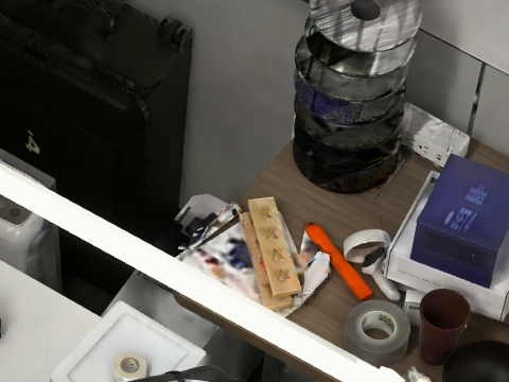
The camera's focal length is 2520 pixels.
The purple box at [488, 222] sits 14ft from the camera.
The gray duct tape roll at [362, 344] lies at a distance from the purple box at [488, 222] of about 1ft.
